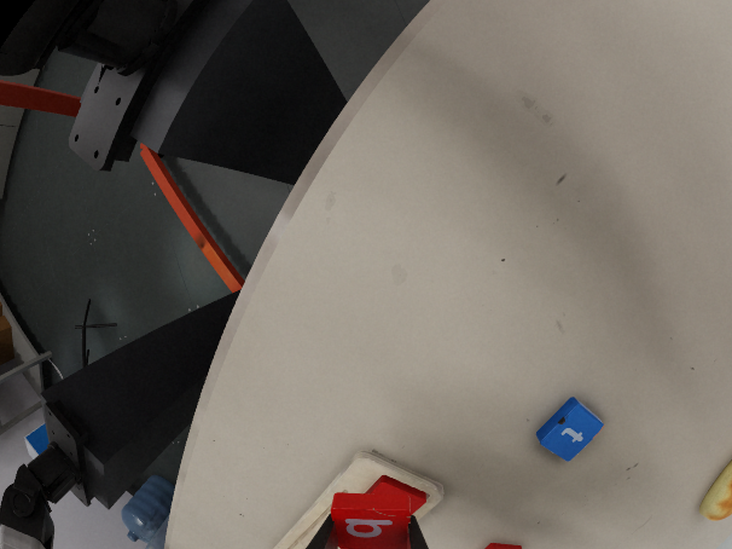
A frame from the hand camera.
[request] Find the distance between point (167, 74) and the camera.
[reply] 16.7 centimetres
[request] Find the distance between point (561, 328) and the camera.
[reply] 14.1 centimetres
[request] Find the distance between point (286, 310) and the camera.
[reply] 15.8 centimetres
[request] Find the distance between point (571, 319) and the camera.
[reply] 13.9 centimetres
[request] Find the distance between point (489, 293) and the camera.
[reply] 14.3 centimetres
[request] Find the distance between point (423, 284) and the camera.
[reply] 14.7 centimetres
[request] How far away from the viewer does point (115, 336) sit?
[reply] 116.5 centimetres
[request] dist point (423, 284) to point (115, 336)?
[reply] 158.7 centimetres
